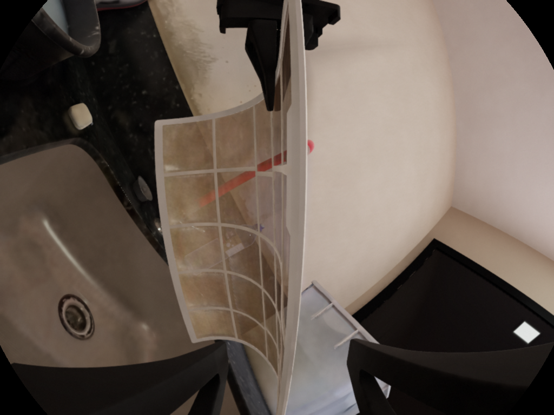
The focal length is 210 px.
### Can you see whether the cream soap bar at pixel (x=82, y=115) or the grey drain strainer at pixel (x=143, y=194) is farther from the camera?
the grey drain strainer

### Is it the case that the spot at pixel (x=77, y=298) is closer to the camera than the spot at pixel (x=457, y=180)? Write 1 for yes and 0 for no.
1

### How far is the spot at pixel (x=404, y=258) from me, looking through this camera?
1.19 meters

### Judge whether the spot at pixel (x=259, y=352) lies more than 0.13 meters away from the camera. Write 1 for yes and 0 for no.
1

